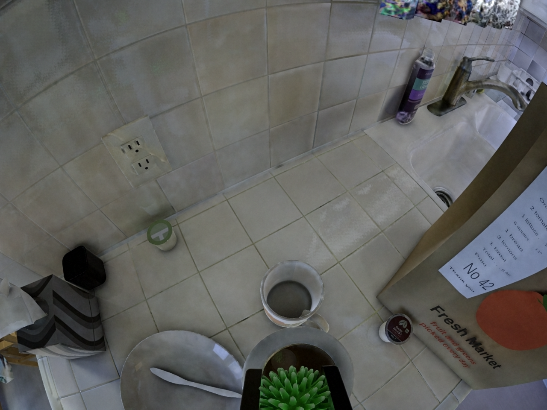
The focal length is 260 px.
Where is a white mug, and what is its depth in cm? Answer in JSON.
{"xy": [295, 291], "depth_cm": 40.3}
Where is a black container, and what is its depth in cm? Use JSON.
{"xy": [83, 269], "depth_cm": 41.4}
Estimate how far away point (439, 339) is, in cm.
31.0
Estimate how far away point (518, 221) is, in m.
0.148
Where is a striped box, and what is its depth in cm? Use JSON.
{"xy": [65, 320], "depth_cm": 26.8}
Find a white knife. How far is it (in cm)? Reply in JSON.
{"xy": [161, 373], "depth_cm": 31.7}
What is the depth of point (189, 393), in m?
0.309
